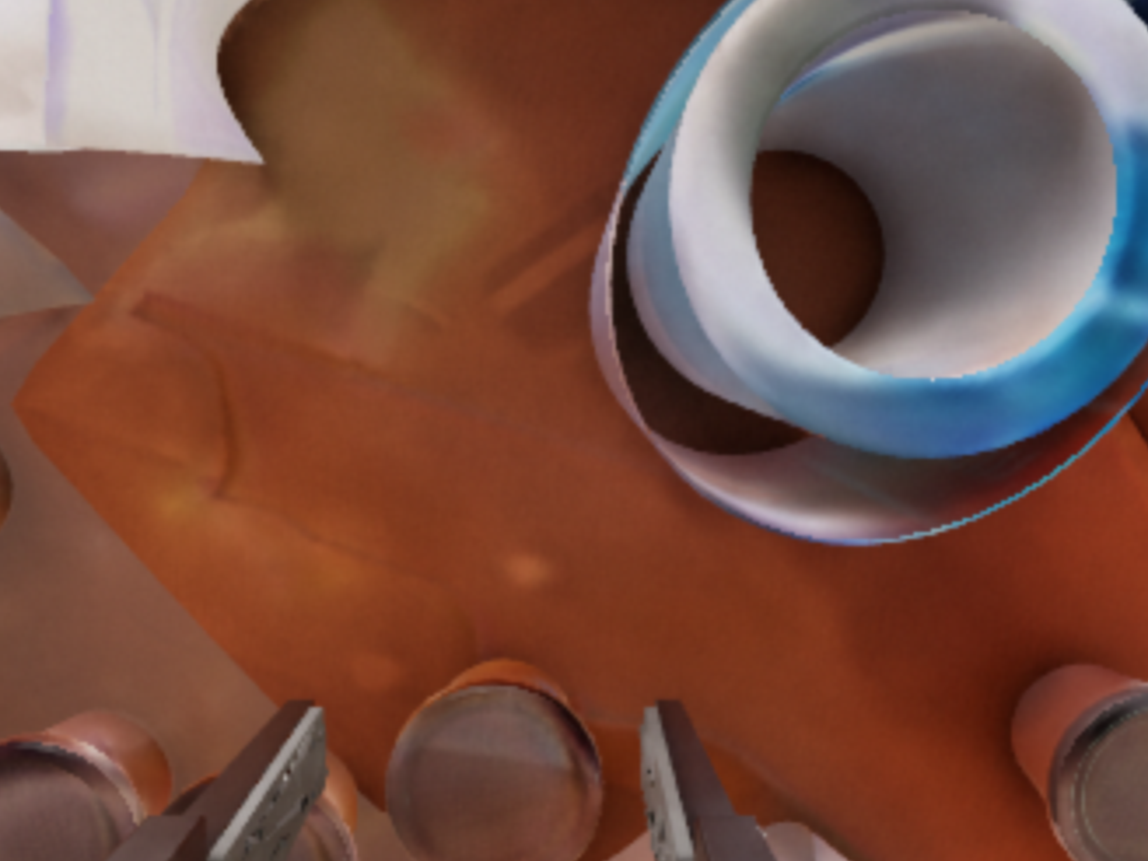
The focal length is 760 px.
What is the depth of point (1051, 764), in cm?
14.5
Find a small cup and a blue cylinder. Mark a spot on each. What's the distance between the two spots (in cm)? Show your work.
Small cup: pixel (537, 771), depth: about 14.3 cm
Blue cylinder: pixel (943, 36), depth: about 9.9 cm
Offset across the image: about 13.0 cm
Depth offset = 14.3 - 9.9 = 4.4 cm
Straight-line distance = sqrt(offset across the image^2 + depth offset^2) = sqrt(13.0^2 + 4.4^2) = 13.7 cm
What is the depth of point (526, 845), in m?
0.14
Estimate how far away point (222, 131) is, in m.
0.15
